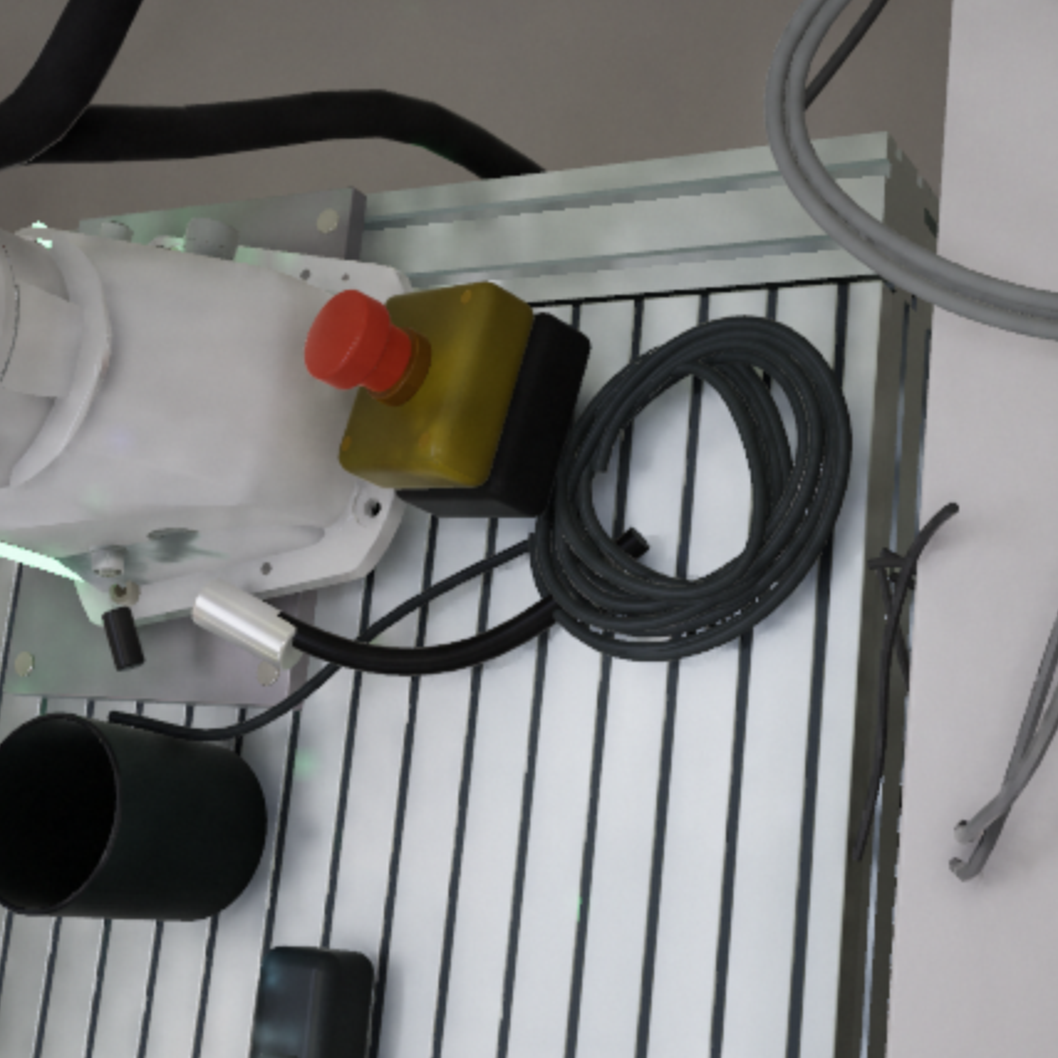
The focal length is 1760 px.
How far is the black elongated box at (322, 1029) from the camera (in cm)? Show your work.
True size ~ 4.7 cm
Edges: (253, 1022), (369, 1034)
Size in the image = sqrt((369 - 253)**2 + (1034 - 1022)**2) = 117 px
Depth = focal length * true size / size in the image = 1760 * 4.7 / 117 = 70.7 cm
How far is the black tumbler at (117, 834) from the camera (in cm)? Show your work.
True size ~ 7.9 cm
Edges: (114, 919), (122, 726)
Size in the image = sqrt((122 - 114)**2 + (919 - 726)**2) = 193 px
Depth = focal length * true size / size in the image = 1760 * 7.9 / 193 = 72.0 cm
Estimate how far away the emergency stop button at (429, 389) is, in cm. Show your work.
True size ~ 10.8 cm
Edges: (305, 355), (569, 428)
Size in the image = sqrt((569 - 305)**2 + (428 - 355)**2) = 274 px
Depth = focal length * true size / size in the image = 1760 * 10.8 / 274 = 69.4 cm
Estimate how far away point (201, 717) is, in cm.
80.0
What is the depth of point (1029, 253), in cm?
55.7
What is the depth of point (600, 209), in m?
0.761
